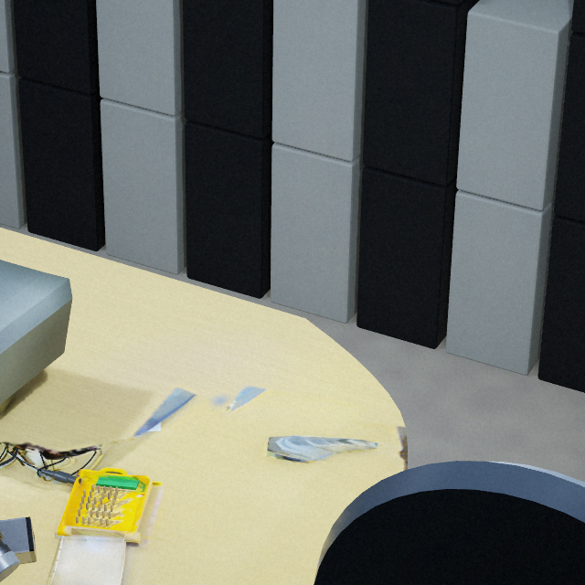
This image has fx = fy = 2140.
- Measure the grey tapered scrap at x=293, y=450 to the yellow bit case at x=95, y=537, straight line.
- ~0.3 m.
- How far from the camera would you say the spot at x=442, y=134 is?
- ~4.5 m.
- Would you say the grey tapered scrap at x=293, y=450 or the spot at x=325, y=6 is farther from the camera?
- The spot at x=325, y=6.
